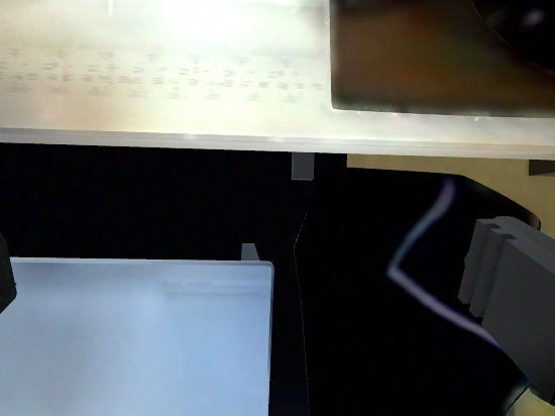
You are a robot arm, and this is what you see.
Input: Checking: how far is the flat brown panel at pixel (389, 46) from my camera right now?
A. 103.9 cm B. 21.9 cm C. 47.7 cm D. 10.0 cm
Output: B
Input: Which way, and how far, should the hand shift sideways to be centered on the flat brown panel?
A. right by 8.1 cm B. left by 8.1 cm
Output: A
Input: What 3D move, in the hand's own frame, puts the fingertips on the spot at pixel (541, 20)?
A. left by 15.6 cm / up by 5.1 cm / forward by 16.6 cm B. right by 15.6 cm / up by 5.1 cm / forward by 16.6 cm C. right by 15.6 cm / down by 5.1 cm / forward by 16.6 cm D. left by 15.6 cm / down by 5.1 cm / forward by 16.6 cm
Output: B
